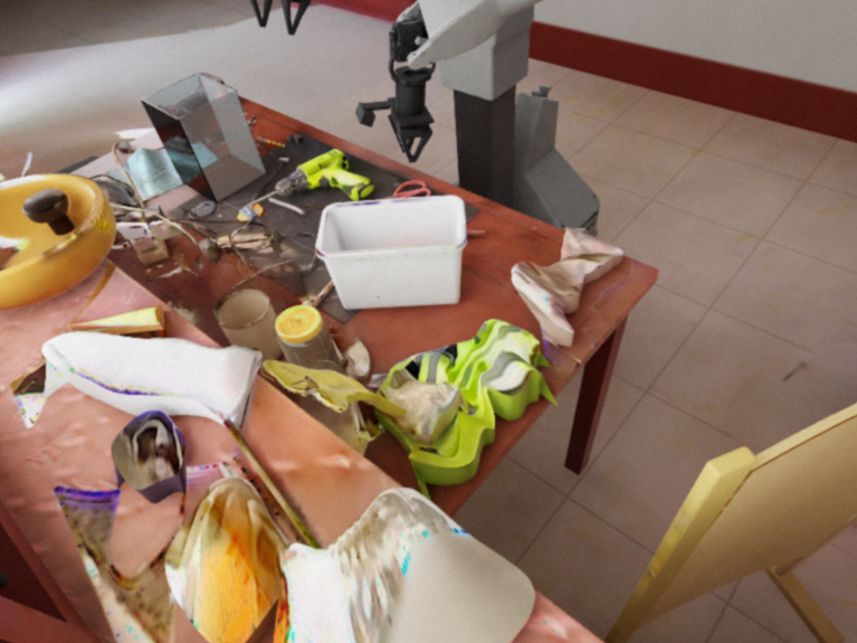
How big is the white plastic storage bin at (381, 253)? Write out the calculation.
Physical size ≈ 23.8 cm
Edge pixels: (317, 256), (462, 249)
Apparent size = √((462 − 317)² + (256 − 249)²) = 145 px
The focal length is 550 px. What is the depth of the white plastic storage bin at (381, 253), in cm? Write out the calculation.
Distance from the camera = focal length × physical size / apparent size = 550 × 23.8 / 145 = 90.3 cm
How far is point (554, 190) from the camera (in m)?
1.695
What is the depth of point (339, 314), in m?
1.012
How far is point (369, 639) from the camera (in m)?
0.442
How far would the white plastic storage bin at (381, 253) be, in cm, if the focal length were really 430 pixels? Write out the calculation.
Distance from the camera = focal length × physical size / apparent size = 430 × 23.8 / 145 = 70.6 cm
